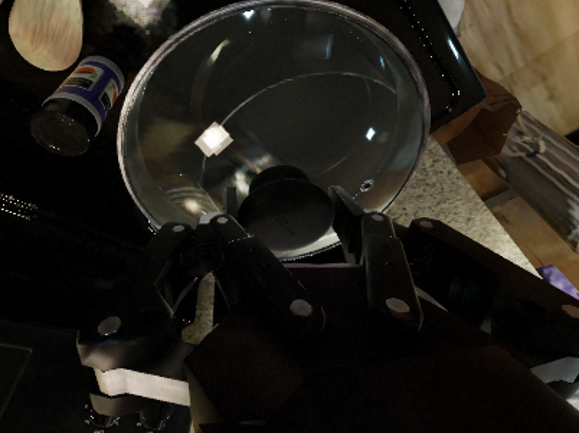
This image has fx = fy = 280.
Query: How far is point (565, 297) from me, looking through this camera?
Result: 103 mm
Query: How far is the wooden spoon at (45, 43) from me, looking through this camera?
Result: 204 mm
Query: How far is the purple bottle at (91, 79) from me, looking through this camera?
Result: 207 mm
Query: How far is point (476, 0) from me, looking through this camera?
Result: 1121 mm
